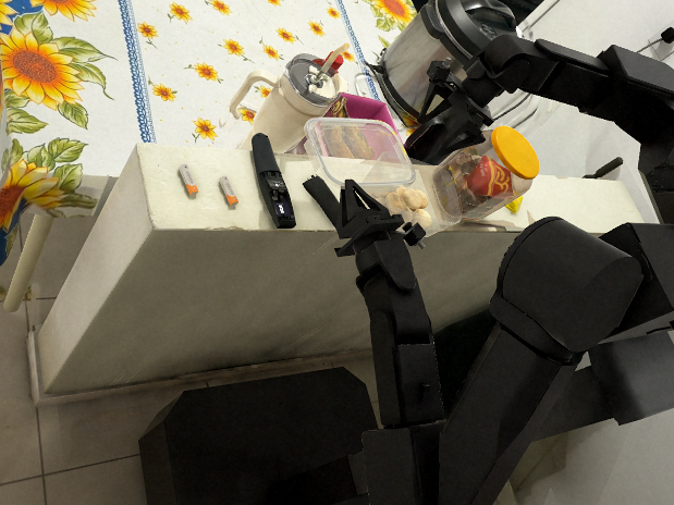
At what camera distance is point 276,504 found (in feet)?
4.83

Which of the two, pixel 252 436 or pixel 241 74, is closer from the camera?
pixel 241 74

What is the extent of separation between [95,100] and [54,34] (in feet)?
0.51

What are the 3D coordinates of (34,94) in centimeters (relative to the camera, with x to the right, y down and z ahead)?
(-52.3, -27.4, 104.9)

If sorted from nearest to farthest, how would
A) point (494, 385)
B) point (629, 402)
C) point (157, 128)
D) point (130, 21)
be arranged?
1. point (494, 385)
2. point (629, 402)
3. point (157, 128)
4. point (130, 21)

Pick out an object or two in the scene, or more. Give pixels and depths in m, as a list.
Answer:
- black handheld gadget [261,148]: 1.033 m
- tumbler lid [332,88]: 1.081 m
- clear plastic container [332,151]: 0.935 m

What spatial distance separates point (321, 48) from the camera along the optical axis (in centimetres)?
155.3

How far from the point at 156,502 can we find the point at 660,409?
3.859ft

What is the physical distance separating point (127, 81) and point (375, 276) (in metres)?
0.66

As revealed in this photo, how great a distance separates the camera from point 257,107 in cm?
132.8

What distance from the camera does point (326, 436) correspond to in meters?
1.64

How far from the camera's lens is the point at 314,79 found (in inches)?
41.55

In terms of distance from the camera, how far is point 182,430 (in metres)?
1.44

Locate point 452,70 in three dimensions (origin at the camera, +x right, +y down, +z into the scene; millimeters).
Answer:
(287, -453, 1485)

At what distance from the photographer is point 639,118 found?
3.508 ft

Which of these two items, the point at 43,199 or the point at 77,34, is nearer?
the point at 43,199

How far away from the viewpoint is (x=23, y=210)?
1.07 m

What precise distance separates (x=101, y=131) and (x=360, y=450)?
42.51 inches
